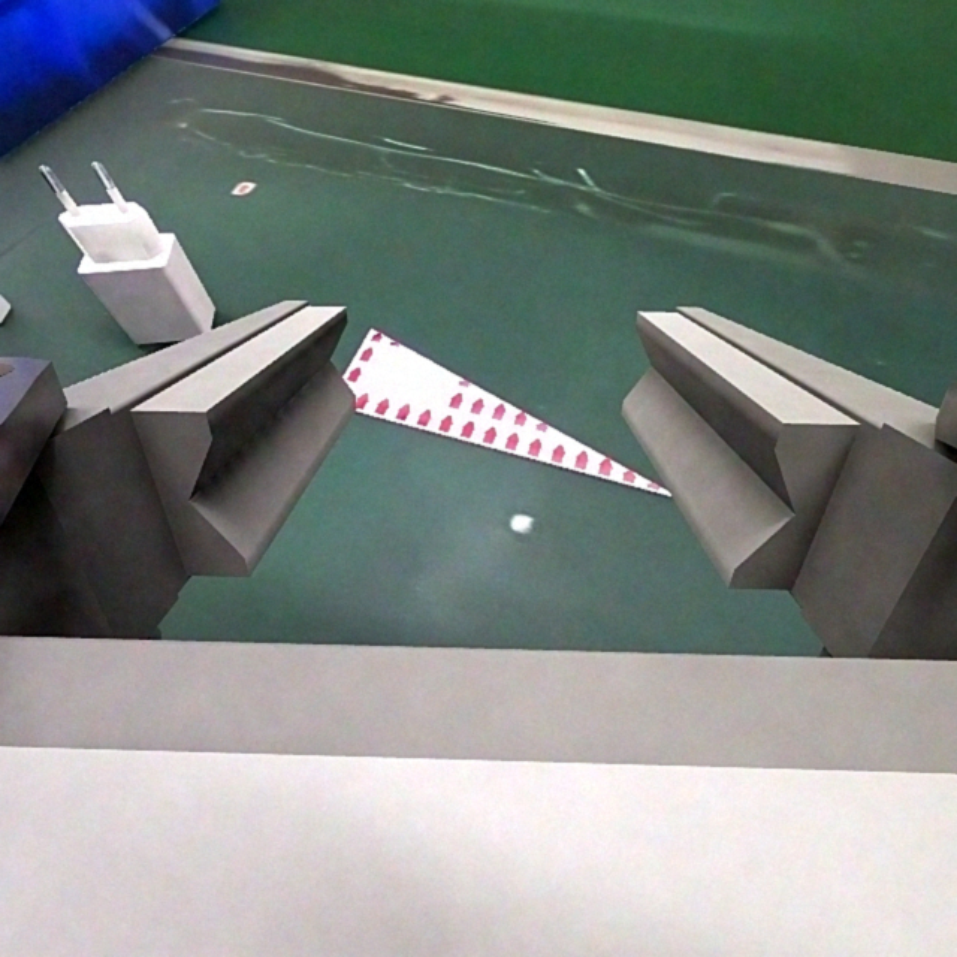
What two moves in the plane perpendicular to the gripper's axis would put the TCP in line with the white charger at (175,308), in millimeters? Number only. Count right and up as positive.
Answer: [-149, -16]
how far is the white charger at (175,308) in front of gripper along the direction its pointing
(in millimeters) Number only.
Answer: 138
